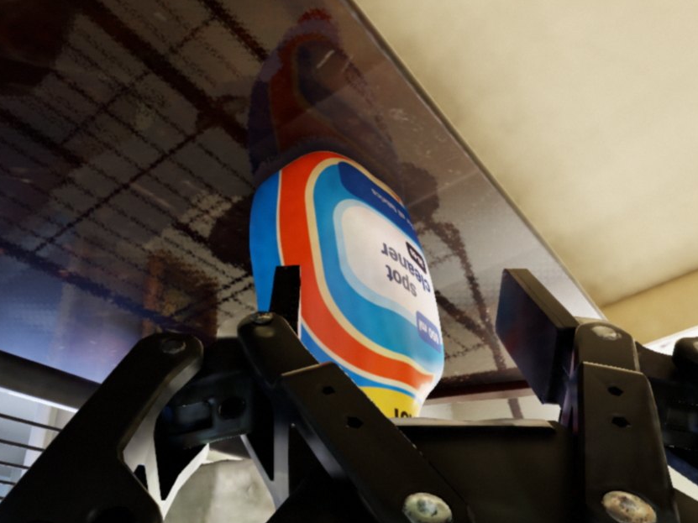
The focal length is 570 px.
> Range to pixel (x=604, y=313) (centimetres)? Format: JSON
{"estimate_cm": 78.5}
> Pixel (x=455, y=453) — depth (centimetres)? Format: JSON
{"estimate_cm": 9.1}
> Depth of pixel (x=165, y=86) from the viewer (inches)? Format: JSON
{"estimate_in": 11.3}
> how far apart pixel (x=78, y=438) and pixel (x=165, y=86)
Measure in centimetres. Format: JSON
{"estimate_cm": 24.0}
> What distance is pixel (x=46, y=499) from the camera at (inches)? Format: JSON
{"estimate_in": 3.0}
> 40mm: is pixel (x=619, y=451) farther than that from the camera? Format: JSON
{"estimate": true}
